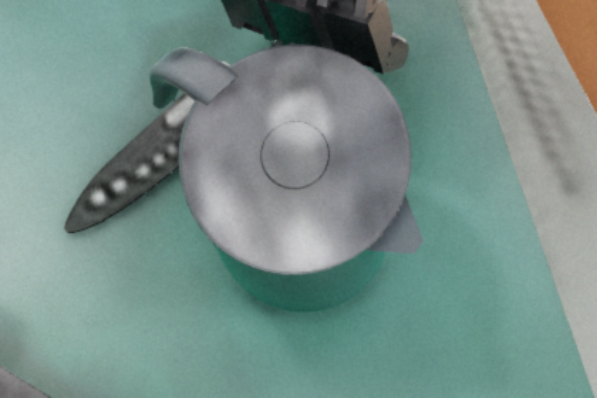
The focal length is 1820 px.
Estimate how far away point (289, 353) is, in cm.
122.0
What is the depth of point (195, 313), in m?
1.229
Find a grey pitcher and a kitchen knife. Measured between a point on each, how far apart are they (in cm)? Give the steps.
Grey pitcher: pixel (275, 293), depth ≈ 115.2 cm
Kitchen knife: pixel (148, 155), depth ≈ 125.9 cm
Gap across the image ≈ 12.2 cm
Depth gap = 125.9 − 115.2 = 10.7 cm
Total distance = √(gap across the image² + depth gap²) = √(12.2² + 10.7²) = 16.2 cm
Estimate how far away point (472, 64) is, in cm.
128.3
